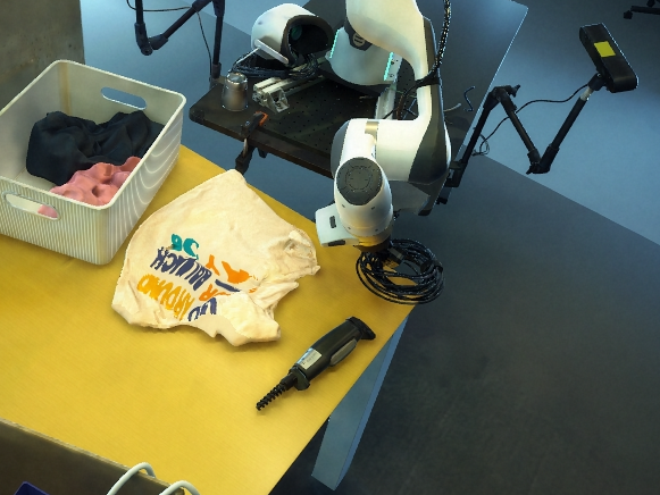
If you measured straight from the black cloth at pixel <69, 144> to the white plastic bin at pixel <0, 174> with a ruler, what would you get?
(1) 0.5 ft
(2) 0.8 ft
(1)
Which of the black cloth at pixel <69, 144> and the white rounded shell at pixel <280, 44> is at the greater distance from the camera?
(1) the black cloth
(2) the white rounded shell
(2)
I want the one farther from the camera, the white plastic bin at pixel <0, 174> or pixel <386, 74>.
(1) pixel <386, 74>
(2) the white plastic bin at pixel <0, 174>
(1)
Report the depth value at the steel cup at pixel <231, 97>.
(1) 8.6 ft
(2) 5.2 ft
(2)
